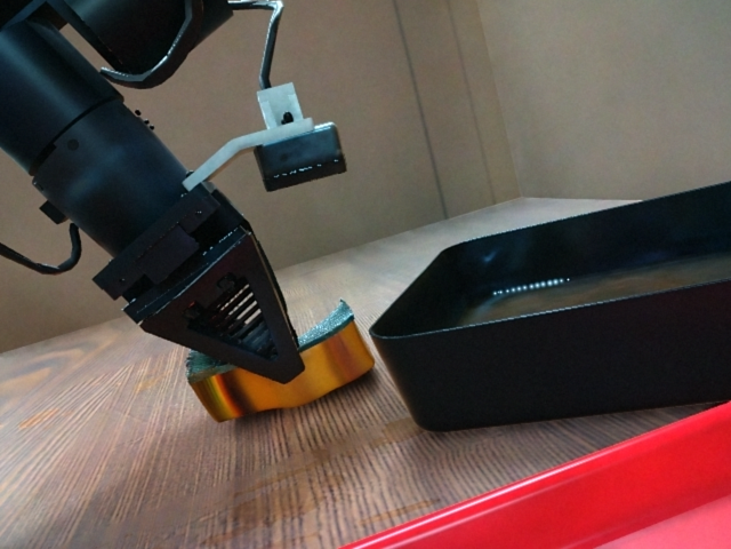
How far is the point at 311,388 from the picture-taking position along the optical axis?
1.057ft

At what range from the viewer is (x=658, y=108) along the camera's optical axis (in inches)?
22.42

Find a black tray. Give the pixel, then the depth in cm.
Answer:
[495, 308], 36.8 cm

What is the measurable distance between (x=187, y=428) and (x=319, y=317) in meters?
0.194

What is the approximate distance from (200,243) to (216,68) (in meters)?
0.625

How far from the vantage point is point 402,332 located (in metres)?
0.283

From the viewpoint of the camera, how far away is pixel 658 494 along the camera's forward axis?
0.533ft

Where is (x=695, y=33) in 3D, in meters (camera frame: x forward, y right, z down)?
(0.501, 0.259, -0.189)

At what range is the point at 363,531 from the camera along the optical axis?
198 mm

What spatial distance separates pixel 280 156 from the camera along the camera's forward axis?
0.302 meters

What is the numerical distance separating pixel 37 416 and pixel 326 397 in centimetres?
25.4

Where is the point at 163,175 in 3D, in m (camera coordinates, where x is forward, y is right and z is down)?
(0.302, -0.096, -0.047)

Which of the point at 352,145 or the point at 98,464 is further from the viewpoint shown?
the point at 352,145

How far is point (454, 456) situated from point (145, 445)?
181 millimetres

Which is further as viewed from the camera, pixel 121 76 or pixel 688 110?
pixel 688 110

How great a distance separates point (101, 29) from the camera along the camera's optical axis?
0.282m

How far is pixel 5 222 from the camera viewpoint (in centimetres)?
83.3

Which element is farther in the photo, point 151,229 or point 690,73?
point 690,73
